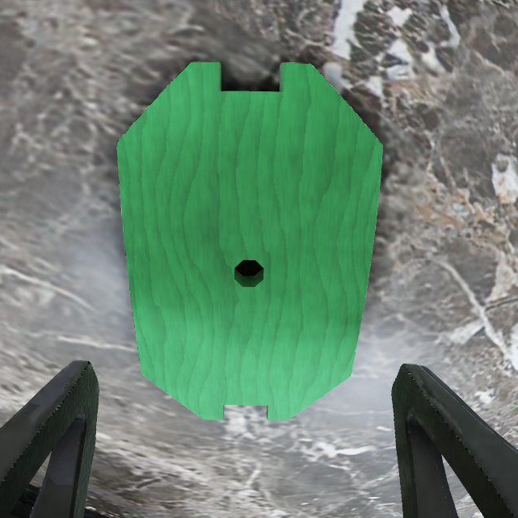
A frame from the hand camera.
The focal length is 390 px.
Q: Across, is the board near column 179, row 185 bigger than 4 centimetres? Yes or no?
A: Yes.
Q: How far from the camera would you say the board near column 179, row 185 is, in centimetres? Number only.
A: 9.8
